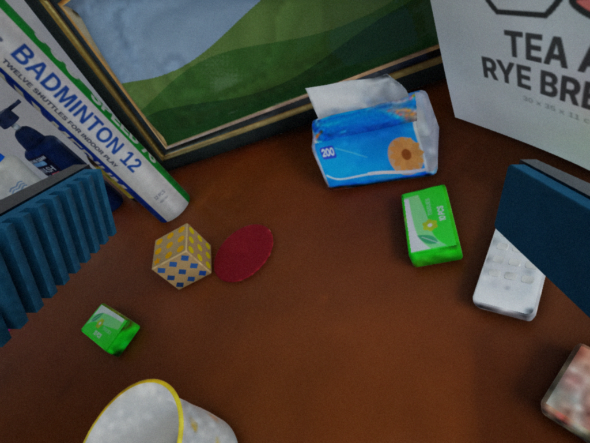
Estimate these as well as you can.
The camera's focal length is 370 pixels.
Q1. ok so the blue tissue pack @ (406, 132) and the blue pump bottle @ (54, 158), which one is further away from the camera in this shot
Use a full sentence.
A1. Depth comparison of the blue tissue pack @ (406, 132) and the blue pump bottle @ (54, 158): the farther is the blue pump bottle.

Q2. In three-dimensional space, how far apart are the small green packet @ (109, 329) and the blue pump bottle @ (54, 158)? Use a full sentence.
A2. As the crow flies, the small green packet @ (109, 329) to the blue pump bottle @ (54, 158) is 35.9cm.

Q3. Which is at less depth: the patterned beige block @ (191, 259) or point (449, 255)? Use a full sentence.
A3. In the depth comparison of the patterned beige block @ (191, 259) and point (449, 255), the closer one is point (449, 255).

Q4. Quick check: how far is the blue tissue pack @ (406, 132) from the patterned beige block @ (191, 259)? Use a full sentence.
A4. Taking depth into account, the blue tissue pack @ (406, 132) and the patterned beige block @ (191, 259) are 29.9cm apart.

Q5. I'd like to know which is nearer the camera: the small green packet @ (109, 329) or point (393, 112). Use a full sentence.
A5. Between the small green packet @ (109, 329) and point (393, 112), the one that comes first in depth is point (393, 112).

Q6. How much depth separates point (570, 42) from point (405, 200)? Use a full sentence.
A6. How much farther point (405, 200) is than point (570, 42) from the camera: 10.9cm.

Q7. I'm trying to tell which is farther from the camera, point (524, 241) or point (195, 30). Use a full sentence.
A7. Of point (524, 241) and point (195, 30), the one with the larger depth is point (195, 30).

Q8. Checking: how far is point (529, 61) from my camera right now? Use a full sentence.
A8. Point (529, 61) is at a depth of 32.6cm.

